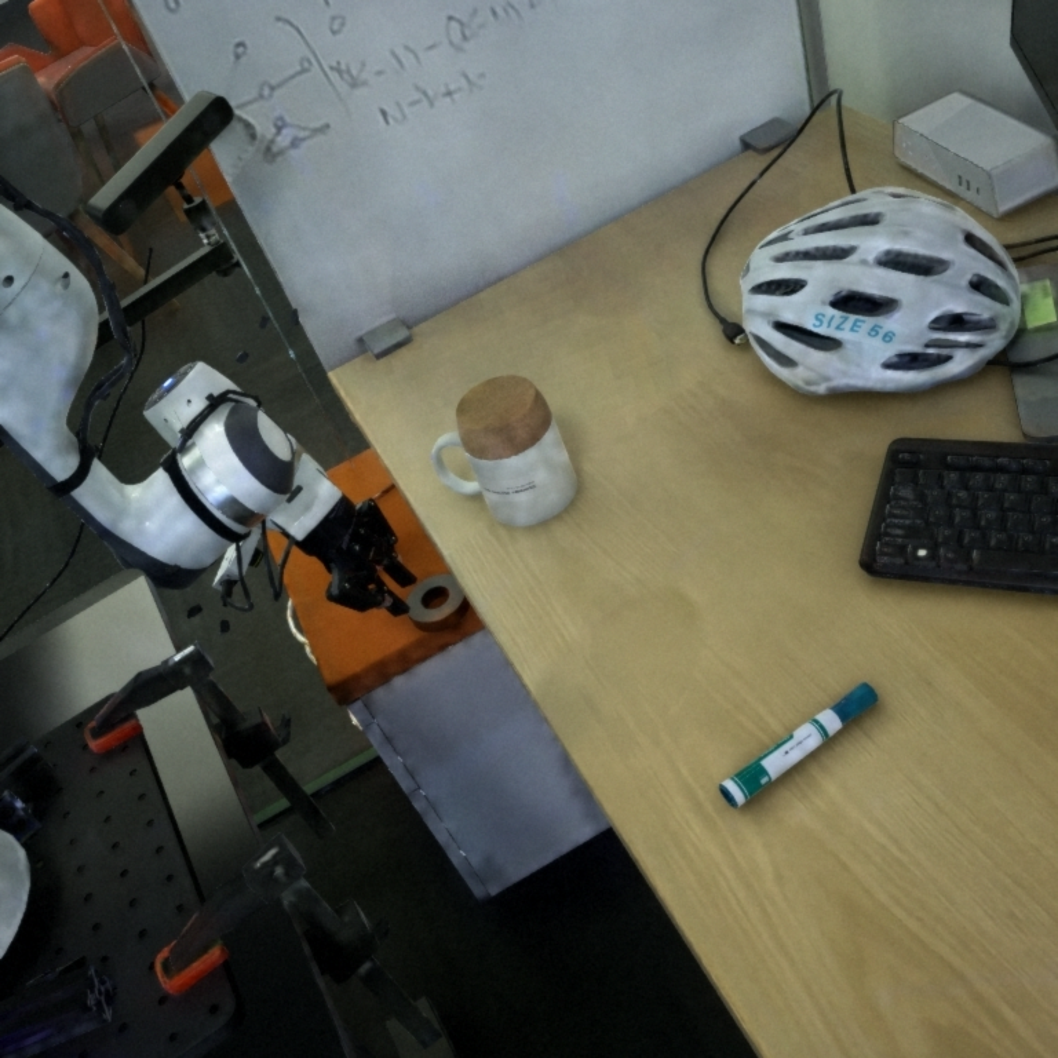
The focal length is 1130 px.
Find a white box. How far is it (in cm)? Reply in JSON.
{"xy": [980, 160], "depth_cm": 114.6}
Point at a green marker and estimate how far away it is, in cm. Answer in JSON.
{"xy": [821, 723], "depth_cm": 78.6}
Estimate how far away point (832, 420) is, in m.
1.026
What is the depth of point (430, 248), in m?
1.358
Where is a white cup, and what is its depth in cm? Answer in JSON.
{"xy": [504, 449], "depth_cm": 98.6}
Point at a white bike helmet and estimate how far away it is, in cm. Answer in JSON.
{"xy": [936, 303], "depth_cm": 96.4}
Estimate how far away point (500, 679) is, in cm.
139.9
